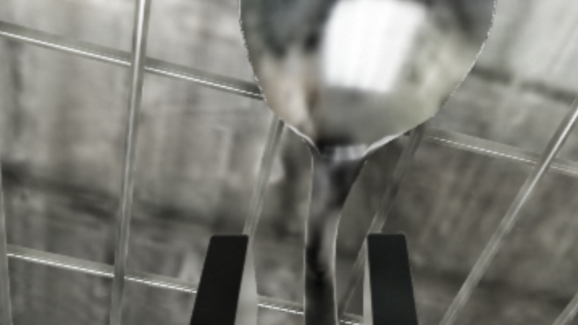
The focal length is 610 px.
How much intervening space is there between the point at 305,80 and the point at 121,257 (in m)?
0.067

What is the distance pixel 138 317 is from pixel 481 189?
10.7 cm

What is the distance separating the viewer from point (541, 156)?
0.119 meters

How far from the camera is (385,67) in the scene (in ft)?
0.340

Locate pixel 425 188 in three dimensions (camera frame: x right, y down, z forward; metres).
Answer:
(0.035, 0.007, 0.156)

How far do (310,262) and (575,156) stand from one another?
72 mm

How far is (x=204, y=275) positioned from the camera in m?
0.105

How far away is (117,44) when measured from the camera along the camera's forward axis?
14.1 centimetres

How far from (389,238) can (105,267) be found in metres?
0.076

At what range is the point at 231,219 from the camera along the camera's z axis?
16.5 cm

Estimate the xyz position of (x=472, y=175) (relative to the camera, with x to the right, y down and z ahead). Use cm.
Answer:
(4.6, 0.3, 15.2)

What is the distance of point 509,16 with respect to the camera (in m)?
0.128

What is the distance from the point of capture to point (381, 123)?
106 mm

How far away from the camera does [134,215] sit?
0.166 meters

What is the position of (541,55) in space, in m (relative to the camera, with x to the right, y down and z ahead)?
(0.056, -0.024, 0.131)

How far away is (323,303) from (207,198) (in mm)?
45

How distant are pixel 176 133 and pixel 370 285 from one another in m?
0.071

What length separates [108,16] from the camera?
5.44 inches
